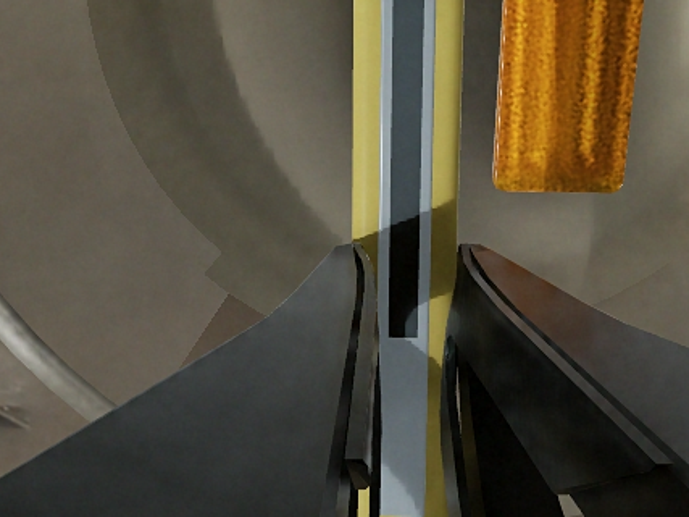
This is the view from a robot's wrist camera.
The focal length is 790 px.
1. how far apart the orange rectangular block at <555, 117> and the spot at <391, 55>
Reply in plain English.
It's about 0.061 m.
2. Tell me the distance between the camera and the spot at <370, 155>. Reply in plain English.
Roughly 0.094 m.
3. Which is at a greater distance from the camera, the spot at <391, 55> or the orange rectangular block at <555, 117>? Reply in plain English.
The orange rectangular block at <555, 117> lies farther out.
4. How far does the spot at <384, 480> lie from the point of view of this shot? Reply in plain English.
Approximately 0.101 m.
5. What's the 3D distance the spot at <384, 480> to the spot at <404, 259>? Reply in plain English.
They're about 0.029 m apart.
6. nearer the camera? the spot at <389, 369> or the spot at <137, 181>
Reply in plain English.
The spot at <389, 369> is closer.
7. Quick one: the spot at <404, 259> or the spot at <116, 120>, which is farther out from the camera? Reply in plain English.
The spot at <116, 120> is more distant.
